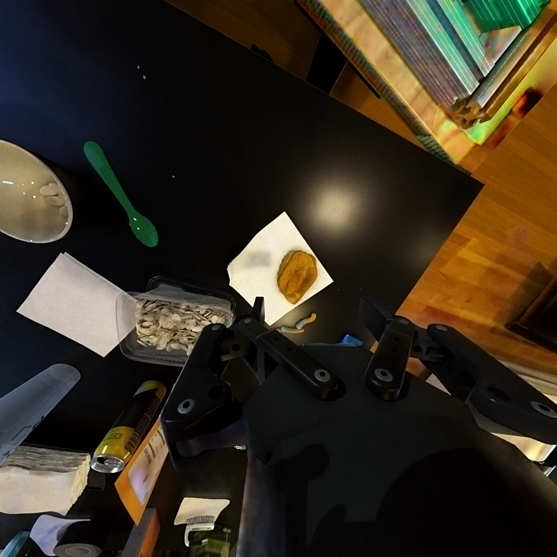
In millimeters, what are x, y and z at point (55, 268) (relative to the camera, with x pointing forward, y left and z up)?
(305, 386, 16)

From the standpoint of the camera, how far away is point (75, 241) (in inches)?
11.64

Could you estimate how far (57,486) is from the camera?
42.3 cm

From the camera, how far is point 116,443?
0.982 ft

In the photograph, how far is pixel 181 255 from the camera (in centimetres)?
31.6

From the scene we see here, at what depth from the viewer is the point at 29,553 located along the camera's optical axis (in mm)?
841

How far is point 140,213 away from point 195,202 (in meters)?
0.091

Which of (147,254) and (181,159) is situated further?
(147,254)

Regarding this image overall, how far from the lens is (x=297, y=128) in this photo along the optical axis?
0.259 m

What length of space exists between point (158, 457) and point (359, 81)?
1.454 meters

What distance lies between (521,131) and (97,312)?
193.6 centimetres

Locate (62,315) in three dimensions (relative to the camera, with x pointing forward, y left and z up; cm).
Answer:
(33.9, 41.6, -7.2)

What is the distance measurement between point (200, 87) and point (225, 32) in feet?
2.962

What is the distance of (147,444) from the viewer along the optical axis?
0.293 metres

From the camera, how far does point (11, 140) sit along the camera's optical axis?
9.51 inches

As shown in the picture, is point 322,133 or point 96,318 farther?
point 96,318

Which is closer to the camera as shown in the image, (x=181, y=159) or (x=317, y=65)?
(x=181, y=159)
